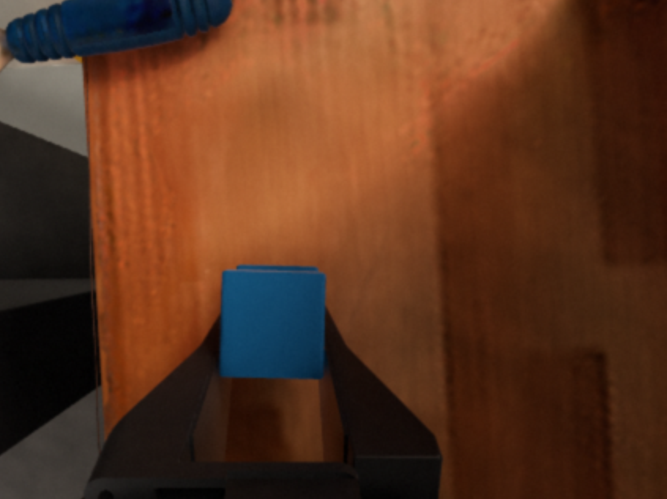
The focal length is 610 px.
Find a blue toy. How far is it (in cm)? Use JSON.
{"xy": [251, 310], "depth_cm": 17.5}
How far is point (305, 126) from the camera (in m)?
0.235
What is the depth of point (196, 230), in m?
0.235
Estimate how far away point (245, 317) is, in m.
0.175
